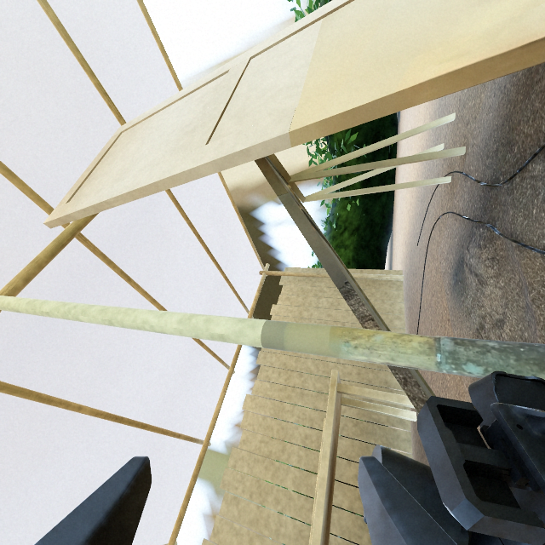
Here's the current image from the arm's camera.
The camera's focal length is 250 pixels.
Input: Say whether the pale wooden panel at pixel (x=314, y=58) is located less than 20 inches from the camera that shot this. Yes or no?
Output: no
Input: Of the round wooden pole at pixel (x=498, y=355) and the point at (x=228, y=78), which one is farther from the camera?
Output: the point at (x=228, y=78)
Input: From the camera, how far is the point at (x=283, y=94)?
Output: approximately 29.8 inches
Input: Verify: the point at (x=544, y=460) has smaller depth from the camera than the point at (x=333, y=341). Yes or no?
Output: yes
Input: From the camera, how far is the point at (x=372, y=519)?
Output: approximately 2.5 inches
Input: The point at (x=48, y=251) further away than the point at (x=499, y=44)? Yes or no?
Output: yes
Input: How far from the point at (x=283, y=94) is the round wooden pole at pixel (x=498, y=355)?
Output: approximately 33.1 inches
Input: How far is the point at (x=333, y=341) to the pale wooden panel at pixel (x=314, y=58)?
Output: approximately 33.3 inches
